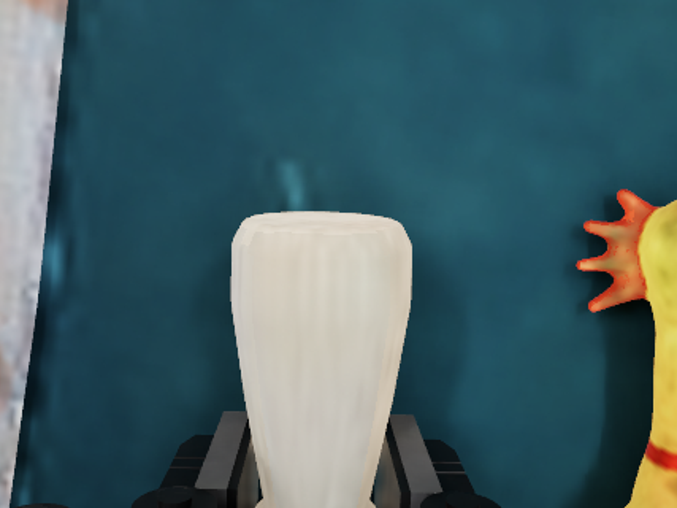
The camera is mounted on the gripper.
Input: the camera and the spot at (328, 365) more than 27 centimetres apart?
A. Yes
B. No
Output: B
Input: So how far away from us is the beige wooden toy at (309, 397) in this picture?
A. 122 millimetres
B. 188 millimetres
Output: A
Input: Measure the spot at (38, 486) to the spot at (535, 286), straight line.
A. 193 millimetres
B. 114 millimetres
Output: B
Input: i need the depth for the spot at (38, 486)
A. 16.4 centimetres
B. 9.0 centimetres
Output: A
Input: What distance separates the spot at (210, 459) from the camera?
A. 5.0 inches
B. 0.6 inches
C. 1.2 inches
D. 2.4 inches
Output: A
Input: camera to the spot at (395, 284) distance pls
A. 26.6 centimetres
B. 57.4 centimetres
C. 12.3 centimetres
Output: C
